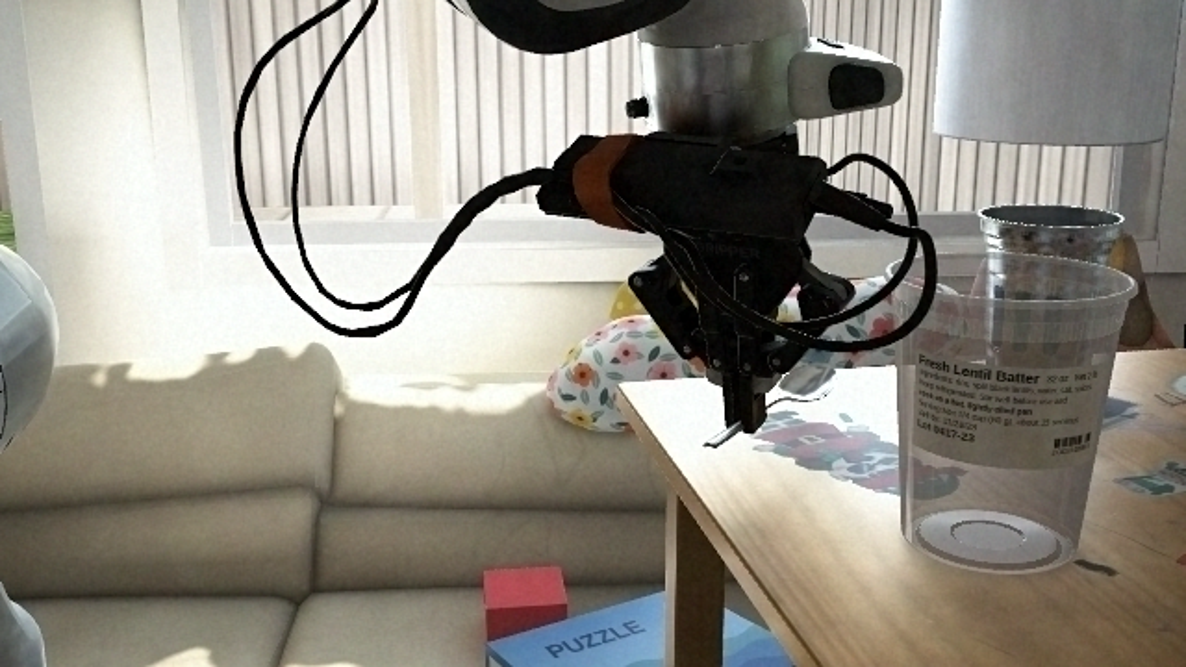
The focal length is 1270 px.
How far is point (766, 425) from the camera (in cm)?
83.0
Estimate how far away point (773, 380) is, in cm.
71.6
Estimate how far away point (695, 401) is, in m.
0.881
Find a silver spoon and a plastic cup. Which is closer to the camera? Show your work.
Silver spoon: pixel (799, 388), depth ~ 82.3 cm
Plastic cup: pixel (971, 367), depth ~ 58.2 cm
Depths: 58.2 < 82.3
Closer to the camera: plastic cup
